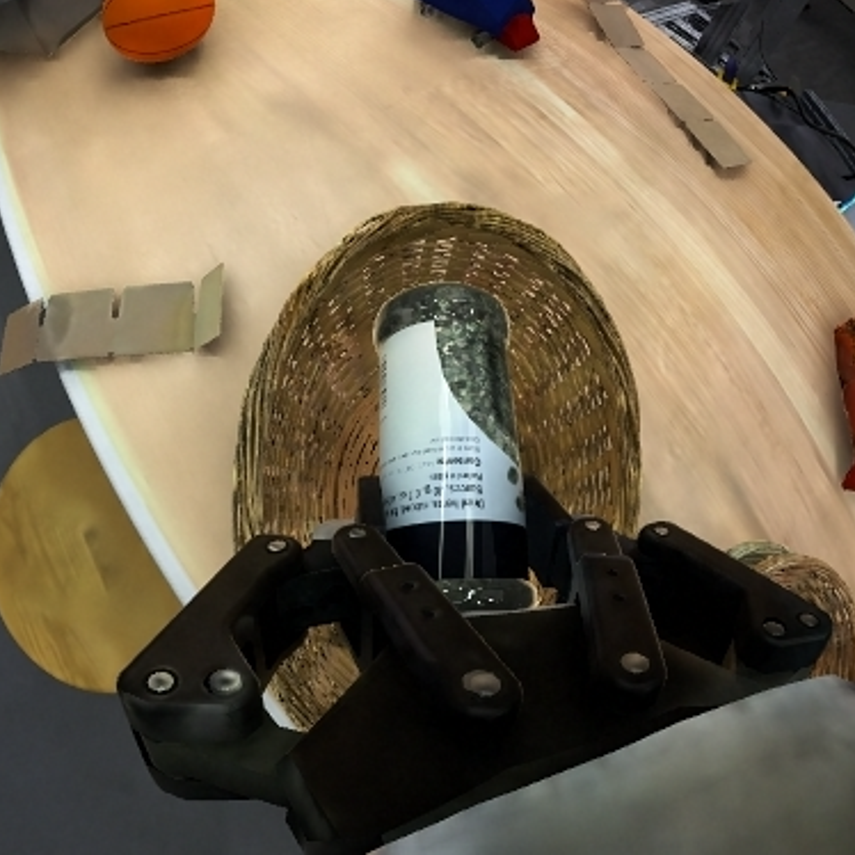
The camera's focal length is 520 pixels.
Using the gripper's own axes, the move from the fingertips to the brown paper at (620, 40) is 20.6 cm to the right, 30.3 cm up and 24.9 cm forward.
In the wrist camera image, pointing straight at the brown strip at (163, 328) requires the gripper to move up.
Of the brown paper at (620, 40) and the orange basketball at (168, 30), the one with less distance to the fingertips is the orange basketball.
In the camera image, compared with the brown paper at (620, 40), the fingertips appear lower.
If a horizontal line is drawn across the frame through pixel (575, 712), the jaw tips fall above it.
